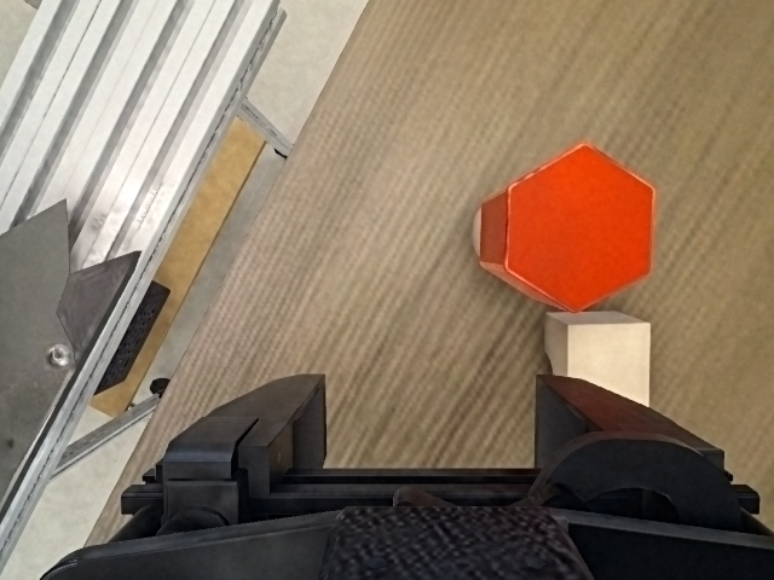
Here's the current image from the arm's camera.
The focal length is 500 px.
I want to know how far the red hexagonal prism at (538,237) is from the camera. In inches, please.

Approx. 5.1 in

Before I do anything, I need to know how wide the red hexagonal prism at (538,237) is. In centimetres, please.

Approx. 4.7 cm

